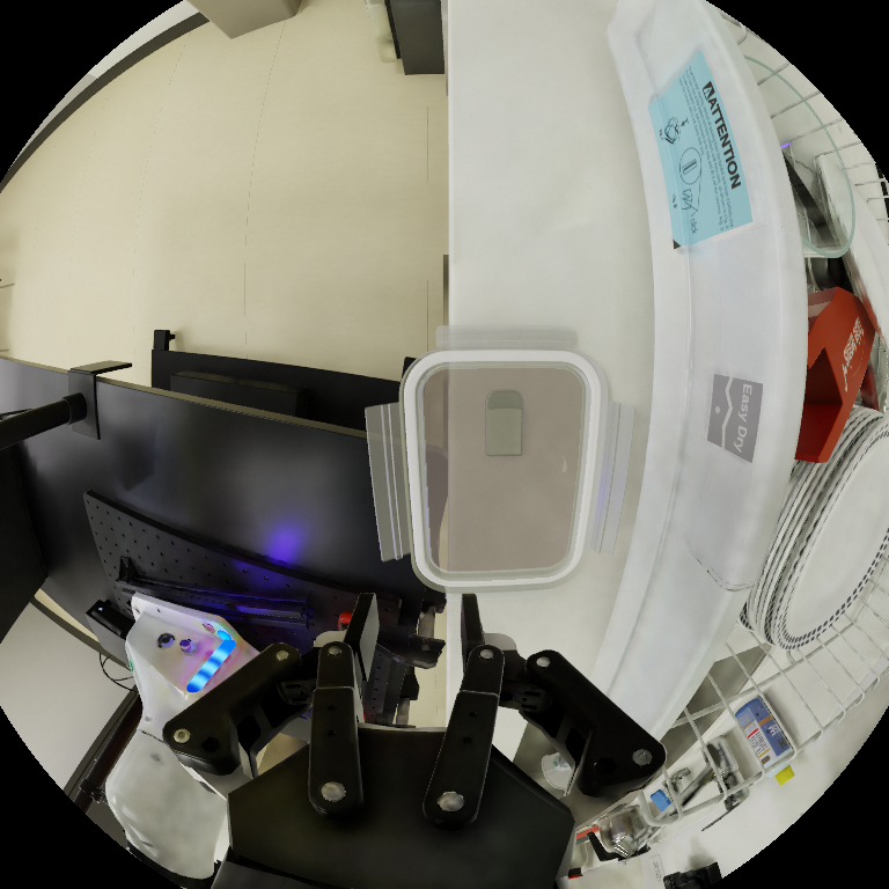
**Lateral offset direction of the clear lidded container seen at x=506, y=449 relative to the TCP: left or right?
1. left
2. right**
2

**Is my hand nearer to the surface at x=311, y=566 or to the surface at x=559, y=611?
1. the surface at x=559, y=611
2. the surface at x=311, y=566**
1

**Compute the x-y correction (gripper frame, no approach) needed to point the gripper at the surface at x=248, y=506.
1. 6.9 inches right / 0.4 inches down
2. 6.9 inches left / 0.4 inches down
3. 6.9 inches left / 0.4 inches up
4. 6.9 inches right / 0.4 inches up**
2

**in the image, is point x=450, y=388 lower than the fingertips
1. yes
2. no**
2

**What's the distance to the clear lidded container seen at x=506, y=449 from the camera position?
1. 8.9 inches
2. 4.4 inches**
1

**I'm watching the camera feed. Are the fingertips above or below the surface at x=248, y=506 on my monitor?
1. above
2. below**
2

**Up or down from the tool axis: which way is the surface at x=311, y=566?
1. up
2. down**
2

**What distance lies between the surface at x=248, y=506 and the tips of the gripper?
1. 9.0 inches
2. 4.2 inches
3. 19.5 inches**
1

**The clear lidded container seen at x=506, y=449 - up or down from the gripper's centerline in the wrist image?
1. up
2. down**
1

